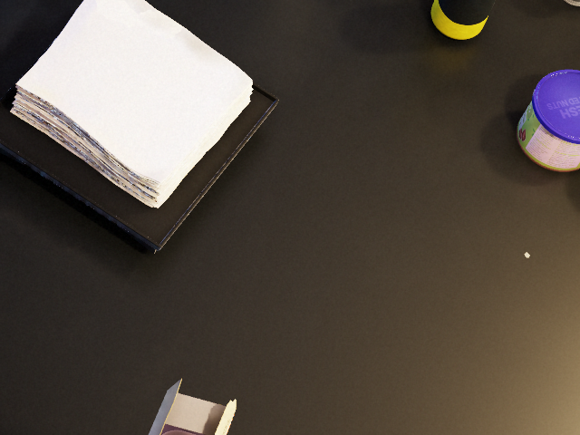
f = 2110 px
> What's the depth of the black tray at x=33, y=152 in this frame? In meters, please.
In this image, the depth of the black tray at x=33, y=152 is roughly 2.02 meters.
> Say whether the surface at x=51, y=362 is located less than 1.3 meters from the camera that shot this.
No.
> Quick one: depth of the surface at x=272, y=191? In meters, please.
The depth of the surface at x=272, y=191 is 2.09 meters.
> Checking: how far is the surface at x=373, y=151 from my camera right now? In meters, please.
The surface at x=373, y=151 is at a depth of 2.14 meters.
